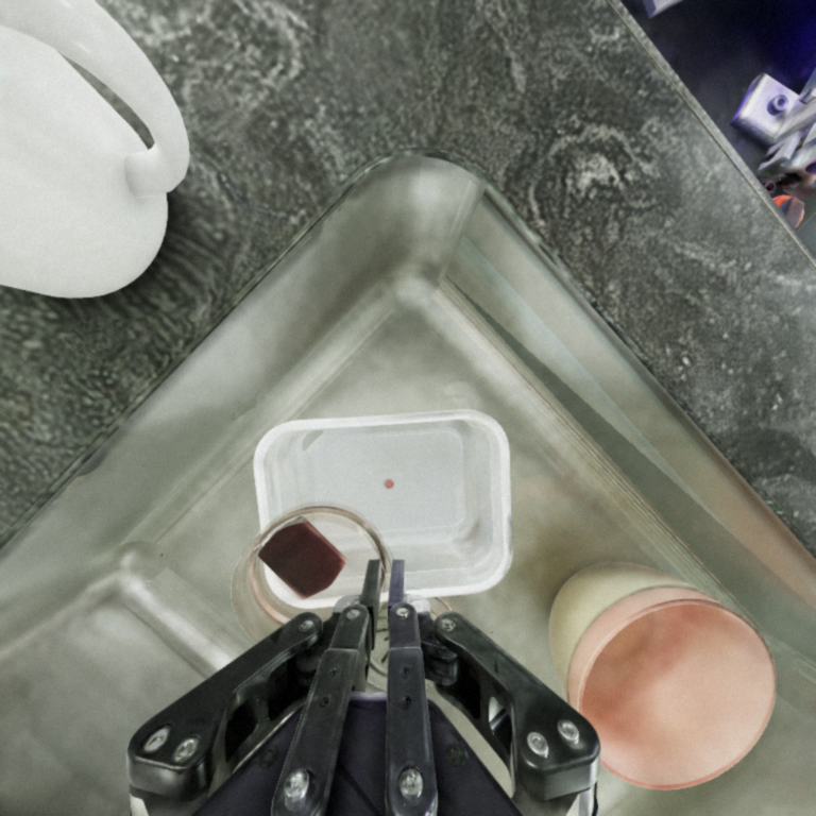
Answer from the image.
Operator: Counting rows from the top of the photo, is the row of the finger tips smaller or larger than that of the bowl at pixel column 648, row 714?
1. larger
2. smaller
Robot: 2. smaller
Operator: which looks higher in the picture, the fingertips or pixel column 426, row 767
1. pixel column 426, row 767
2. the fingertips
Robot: 2. the fingertips
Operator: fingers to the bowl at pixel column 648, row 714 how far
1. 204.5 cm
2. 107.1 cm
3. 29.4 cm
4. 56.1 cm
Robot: 3. 29.4 cm
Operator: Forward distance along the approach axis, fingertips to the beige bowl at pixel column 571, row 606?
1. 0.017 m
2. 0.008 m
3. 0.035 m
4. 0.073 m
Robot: 4. 0.073 m
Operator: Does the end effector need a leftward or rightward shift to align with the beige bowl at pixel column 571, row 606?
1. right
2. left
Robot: 1. right
